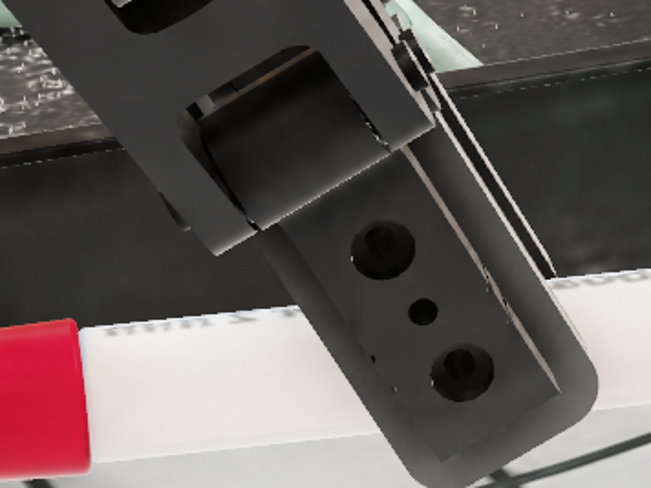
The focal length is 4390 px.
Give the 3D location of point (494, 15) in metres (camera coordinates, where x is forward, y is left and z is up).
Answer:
(0.628, -0.024, 0.033)

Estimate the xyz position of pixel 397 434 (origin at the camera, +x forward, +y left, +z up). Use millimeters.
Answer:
(449, -7, -19)

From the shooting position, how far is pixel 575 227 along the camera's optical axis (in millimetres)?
533

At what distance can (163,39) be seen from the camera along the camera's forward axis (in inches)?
15.26

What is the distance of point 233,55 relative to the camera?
0.39 meters

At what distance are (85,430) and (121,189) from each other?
0.07 meters

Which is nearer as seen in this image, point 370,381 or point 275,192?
point 275,192

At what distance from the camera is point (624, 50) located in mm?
526

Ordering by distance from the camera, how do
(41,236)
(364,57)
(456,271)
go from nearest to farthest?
1. (364,57)
2. (456,271)
3. (41,236)

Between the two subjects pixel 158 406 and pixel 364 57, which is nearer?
pixel 364 57

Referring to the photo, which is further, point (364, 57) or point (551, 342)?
point (551, 342)

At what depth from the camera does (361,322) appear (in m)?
0.43

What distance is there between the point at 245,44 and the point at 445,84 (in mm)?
127

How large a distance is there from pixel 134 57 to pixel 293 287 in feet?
0.19

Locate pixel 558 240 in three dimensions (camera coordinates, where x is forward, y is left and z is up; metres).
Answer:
(0.533, -0.028, 0.000)

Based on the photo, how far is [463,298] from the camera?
17.16 inches

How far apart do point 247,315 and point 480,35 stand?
0.17 metres

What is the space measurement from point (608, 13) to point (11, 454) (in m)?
0.20

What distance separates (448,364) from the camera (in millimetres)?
445

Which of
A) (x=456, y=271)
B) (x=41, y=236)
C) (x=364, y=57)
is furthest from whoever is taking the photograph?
(x=41, y=236)

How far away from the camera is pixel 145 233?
0.51 meters

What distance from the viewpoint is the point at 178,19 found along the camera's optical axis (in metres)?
0.39

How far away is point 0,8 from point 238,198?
0.23 metres
